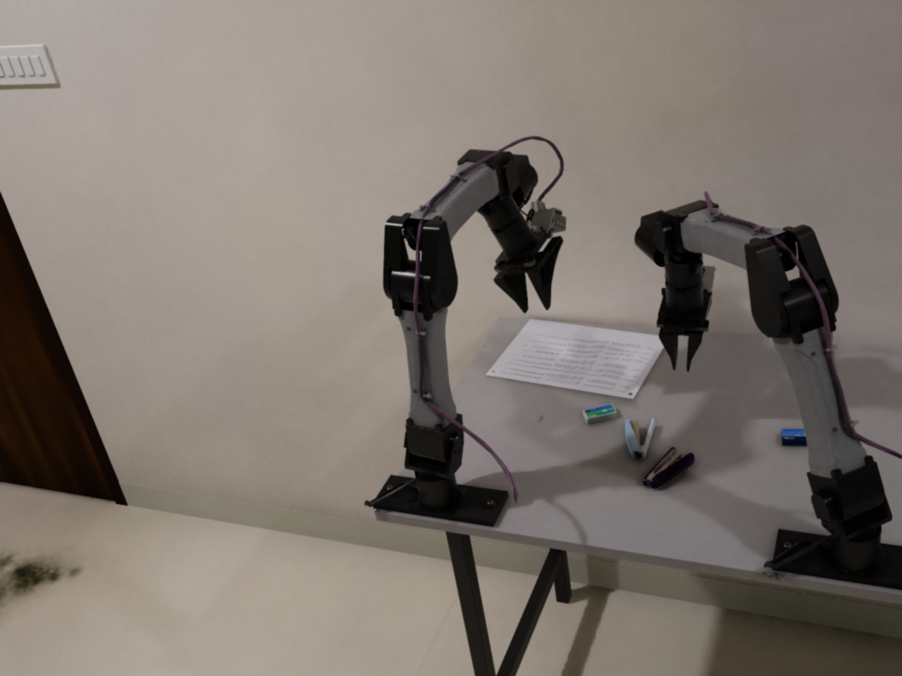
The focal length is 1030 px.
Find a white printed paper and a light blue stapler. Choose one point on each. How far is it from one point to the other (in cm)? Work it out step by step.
White printed paper: at (588, 349), depth ~ 197.3 cm
Light blue stapler: at (640, 453), depth ~ 166.8 cm
Gap across the image ~ 17.1 cm
Depth gap = 197.3 - 166.8 = 30.5 cm
Straight-line distance = sqrt(gap across the image**2 + depth gap**2) = sqrt(17.1**2 + 30.5**2) = 35.0 cm
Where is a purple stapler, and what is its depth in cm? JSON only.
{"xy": [670, 463], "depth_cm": 163.3}
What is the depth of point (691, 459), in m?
1.635
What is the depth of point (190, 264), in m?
2.383
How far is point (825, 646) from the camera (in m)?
2.208
